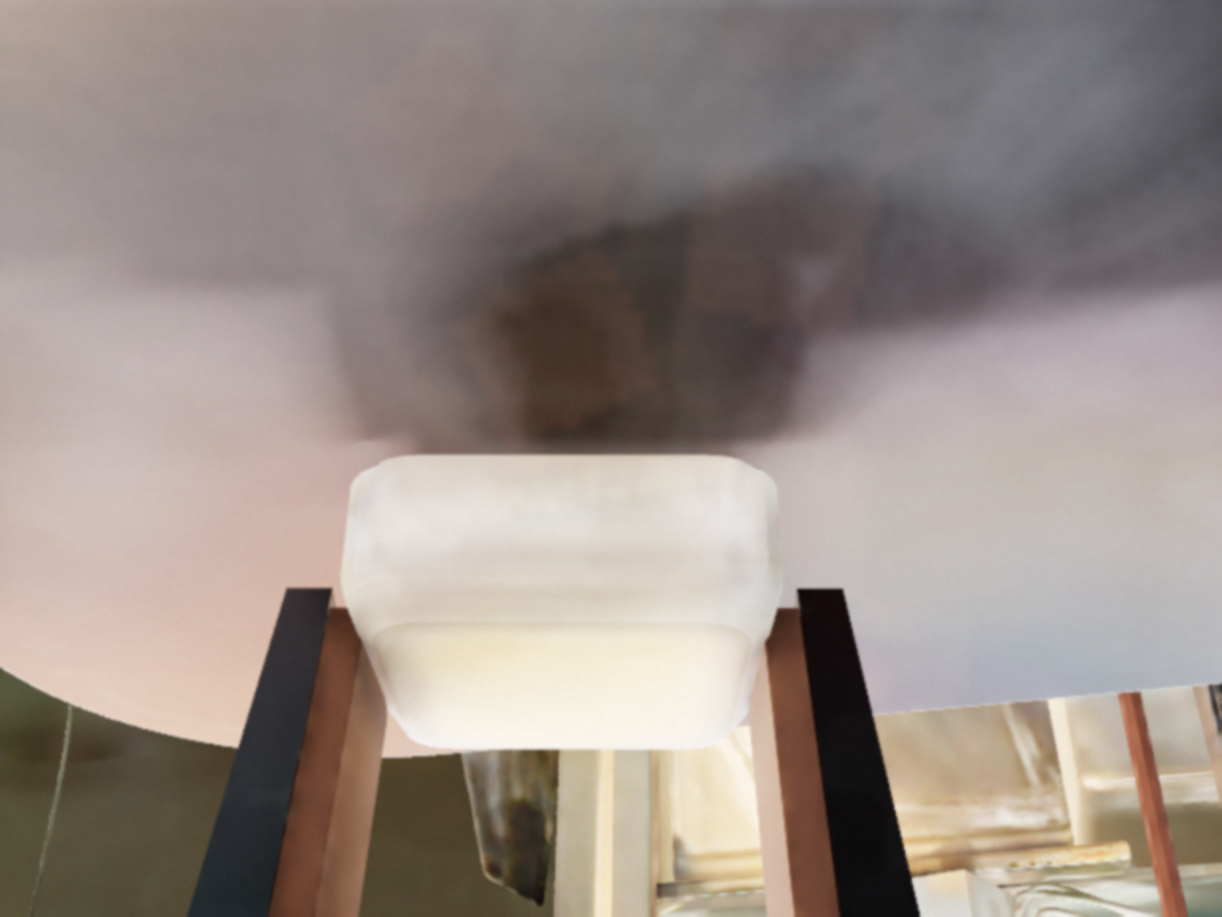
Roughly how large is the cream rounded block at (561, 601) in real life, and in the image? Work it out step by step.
Real size ≈ 3.2 cm
Endpoints: (345, 601), (779, 601)
Apparent size = 779 − 345 = 434 px
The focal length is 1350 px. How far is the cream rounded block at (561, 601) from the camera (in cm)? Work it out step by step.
Depth = focal length × real size ÷ apparent size = 1350 × 3.2 ÷ 434 = 10.0 cm
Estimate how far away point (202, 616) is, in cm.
16.8
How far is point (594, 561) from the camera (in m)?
0.098
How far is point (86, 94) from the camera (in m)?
0.094
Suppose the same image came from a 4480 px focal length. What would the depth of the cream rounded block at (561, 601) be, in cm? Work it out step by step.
Depth = focal length × real size ÷ apparent size = 4480 × 3.2 ÷ 434 = 33.0 cm
